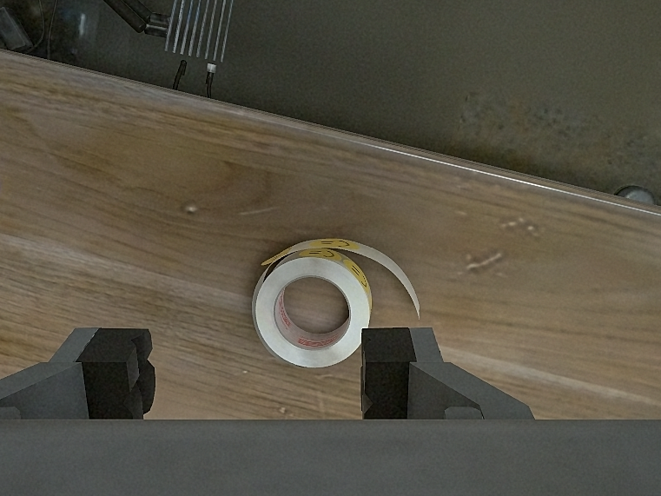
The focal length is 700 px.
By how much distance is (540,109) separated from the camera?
3.999 ft

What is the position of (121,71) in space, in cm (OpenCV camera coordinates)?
(-38.5, -32.4, 128.4)

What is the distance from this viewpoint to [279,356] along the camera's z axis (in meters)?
0.406

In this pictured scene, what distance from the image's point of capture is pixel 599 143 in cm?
122.0

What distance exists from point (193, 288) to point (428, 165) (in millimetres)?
161

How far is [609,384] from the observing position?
0.412 meters

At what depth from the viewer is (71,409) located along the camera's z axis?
0.418ft

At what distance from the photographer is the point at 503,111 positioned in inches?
48.28

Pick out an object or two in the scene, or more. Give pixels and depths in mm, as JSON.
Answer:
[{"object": "smiley-face sticker roll", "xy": [284, 332], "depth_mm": 402}]

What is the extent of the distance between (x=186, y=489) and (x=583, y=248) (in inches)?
14.06

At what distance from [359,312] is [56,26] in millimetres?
1119

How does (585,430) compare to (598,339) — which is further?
(598,339)

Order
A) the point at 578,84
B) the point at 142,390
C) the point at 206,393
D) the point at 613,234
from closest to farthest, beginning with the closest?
the point at 142,390, the point at 613,234, the point at 206,393, the point at 578,84

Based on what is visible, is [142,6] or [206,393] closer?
[206,393]

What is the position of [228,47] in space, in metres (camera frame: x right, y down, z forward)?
(-0.183, -0.361, 1.254)

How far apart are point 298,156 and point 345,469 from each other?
0.331 m

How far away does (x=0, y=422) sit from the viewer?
95 mm

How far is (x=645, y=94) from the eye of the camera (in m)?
1.196
